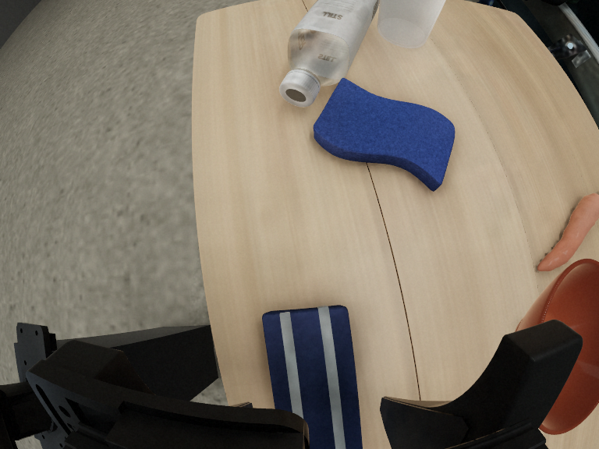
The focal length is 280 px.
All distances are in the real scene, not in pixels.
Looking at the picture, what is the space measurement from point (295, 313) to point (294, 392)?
0.055 meters

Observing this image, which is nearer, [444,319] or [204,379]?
[444,319]

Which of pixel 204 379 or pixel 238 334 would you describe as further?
pixel 204 379

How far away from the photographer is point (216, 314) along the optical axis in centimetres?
20.4

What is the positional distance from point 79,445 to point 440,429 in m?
0.093

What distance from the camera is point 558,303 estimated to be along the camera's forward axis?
168mm

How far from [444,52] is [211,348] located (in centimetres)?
73.8

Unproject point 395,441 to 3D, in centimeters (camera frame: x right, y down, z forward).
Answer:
(4.6, 10.3, 9.7)

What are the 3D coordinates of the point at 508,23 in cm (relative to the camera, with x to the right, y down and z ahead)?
(37.4, -35.8, 29.5)

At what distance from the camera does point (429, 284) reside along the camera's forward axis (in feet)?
0.663

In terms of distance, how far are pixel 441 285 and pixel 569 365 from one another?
177 mm

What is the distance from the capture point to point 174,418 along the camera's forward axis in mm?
32

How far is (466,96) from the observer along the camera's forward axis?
0.815 feet

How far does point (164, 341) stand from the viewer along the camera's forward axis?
0.406 m

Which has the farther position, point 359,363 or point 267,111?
point 267,111

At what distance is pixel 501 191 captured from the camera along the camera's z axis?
0.219 metres

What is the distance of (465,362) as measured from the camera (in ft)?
0.599

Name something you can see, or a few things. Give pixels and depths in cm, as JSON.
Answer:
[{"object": "blue wavy block", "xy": [381, 125], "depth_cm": 21.9}, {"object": "orange vegetable", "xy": [568, 245], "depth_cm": 18.3}]
